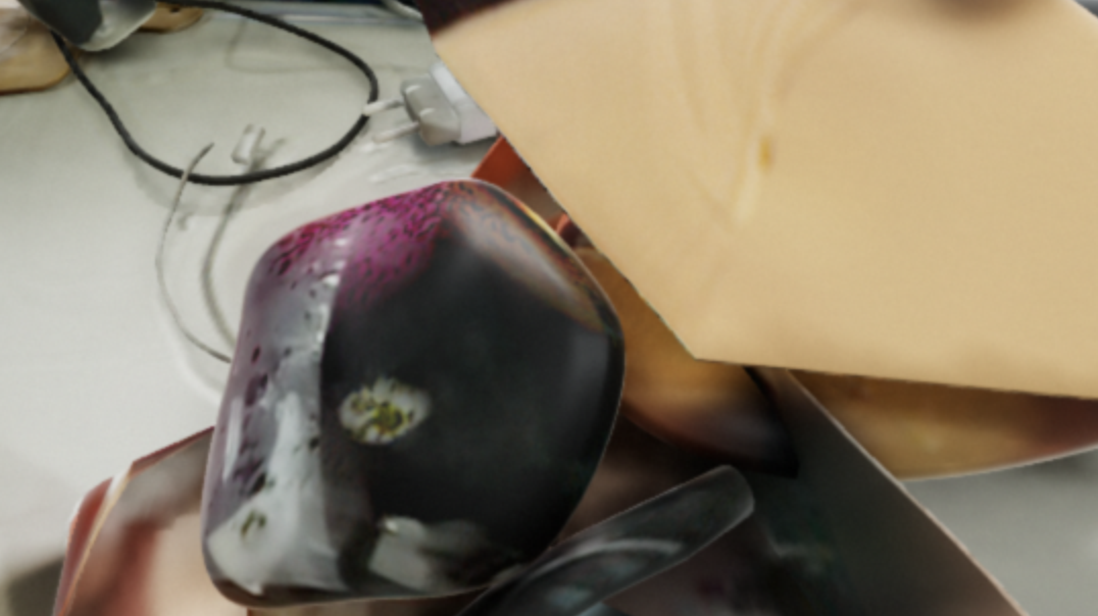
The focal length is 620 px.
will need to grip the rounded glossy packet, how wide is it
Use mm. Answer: 84
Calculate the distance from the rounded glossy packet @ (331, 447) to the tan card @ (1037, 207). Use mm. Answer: 154
